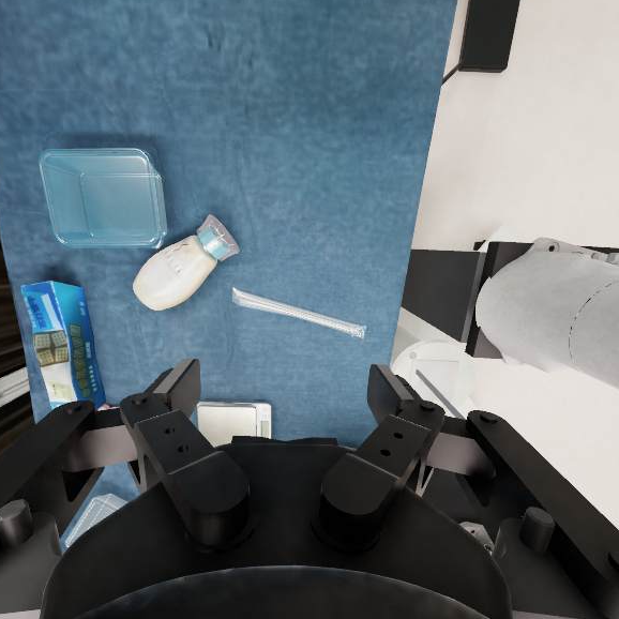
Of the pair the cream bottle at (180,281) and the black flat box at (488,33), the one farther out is the black flat box.
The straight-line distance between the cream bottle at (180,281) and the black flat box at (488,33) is 125.0 centimetres.
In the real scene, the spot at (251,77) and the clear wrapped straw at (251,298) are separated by 28.1 centimetres, point to point.
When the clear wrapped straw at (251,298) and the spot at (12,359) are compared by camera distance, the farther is the spot at (12,359).
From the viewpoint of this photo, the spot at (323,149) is 42.0 centimetres away.
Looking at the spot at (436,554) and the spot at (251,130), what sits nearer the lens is the spot at (436,554).
